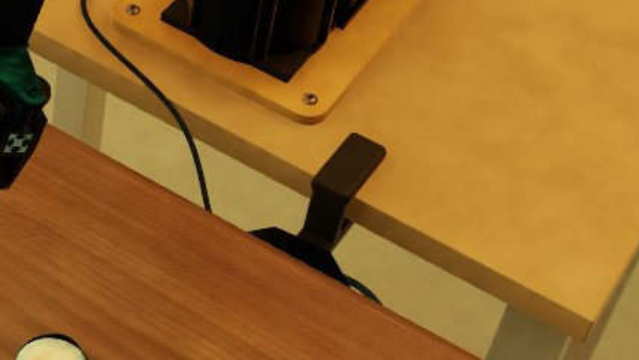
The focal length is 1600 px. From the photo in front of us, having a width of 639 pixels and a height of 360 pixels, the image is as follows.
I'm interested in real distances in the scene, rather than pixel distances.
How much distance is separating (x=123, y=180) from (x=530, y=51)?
28.7 cm

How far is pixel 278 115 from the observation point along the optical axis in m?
0.91

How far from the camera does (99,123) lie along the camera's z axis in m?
1.57

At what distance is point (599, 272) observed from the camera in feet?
2.84

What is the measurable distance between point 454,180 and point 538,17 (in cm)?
16.7

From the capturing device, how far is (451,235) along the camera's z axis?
0.86 metres

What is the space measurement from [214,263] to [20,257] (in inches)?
3.82

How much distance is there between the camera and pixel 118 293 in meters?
0.78

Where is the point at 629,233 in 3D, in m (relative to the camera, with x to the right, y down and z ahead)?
(0.170, 0.029, 0.889)

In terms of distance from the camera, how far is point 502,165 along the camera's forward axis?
35.81 inches

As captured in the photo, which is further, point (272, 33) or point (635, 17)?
point (635, 17)

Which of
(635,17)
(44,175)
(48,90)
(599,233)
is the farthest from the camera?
(635,17)

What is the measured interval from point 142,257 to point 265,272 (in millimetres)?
62

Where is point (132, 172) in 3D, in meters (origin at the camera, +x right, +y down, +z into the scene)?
(-0.099, -0.004, 0.842)

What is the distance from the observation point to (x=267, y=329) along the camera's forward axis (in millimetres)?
784

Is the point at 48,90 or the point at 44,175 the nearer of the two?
the point at 48,90

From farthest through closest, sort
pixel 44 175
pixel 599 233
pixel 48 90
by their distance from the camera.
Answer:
pixel 599 233 → pixel 44 175 → pixel 48 90

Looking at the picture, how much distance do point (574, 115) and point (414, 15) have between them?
0.386 ft

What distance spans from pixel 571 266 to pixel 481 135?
0.10 m

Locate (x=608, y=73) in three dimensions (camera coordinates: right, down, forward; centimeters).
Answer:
(17.6, -6.5, 98.4)

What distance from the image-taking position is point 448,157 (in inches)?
35.67

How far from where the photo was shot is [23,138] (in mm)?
642

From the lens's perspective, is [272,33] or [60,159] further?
[272,33]
